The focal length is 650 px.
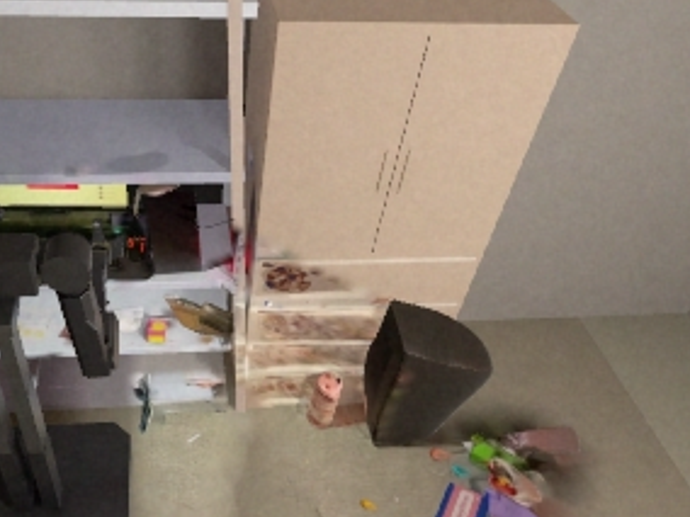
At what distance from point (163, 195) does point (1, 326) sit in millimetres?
696

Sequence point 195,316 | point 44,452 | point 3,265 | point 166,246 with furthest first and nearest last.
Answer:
point 195,316
point 166,246
point 44,452
point 3,265

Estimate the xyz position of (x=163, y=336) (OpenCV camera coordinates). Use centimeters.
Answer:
(-67.9, 29.2, 237.8)

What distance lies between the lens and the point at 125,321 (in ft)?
7.85

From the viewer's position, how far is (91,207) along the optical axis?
227.7 cm

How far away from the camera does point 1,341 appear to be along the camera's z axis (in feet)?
4.80

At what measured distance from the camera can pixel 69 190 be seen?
2.21 meters

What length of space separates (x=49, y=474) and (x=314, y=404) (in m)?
1.13

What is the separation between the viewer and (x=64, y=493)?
2.06m

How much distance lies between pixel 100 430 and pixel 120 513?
34.1cm

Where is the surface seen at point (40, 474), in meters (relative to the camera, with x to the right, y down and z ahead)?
(-0.935, 0.670, 1.862)

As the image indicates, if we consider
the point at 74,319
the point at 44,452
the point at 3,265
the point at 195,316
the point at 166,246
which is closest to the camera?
the point at 3,265

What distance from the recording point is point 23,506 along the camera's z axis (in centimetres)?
196.3

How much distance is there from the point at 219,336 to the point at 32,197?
0.86m

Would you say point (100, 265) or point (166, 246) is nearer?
point (100, 265)

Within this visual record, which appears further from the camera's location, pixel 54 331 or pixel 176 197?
pixel 54 331

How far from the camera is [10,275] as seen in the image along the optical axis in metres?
1.45

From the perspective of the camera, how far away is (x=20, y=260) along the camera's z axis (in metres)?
1.43

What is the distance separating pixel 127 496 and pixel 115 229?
96.2cm

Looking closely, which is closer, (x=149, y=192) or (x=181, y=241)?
(x=149, y=192)

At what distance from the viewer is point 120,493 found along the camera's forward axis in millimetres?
2106

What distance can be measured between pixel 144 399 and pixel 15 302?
1.19 meters

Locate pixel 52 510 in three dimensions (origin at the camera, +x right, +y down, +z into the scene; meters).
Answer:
(-0.968, 0.845, 2.010)
